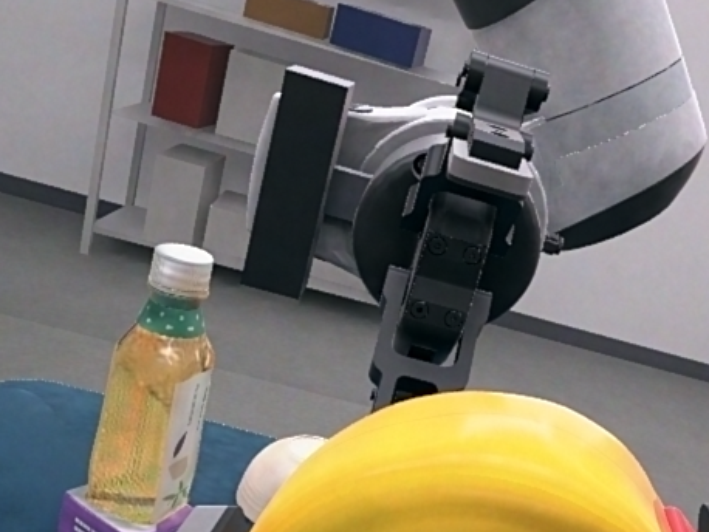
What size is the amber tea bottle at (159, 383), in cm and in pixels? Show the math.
Actual span ≈ 17.1 cm
Edges: (131, 522), (177, 295)
Span in pixels = √((177 − 131)² + (522 − 295)²) = 232 px
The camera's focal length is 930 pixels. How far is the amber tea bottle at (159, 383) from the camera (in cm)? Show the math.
Depth = focal length × actual span ÷ span in pixels = 930 × 17.1 ÷ 232 = 68.5 cm
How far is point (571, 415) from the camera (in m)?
0.14
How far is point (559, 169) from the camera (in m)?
0.46
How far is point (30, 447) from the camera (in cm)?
80.4
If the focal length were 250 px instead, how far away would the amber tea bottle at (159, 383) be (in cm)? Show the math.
Depth = focal length × actual span ÷ span in pixels = 250 × 17.1 ÷ 232 = 18.4 cm
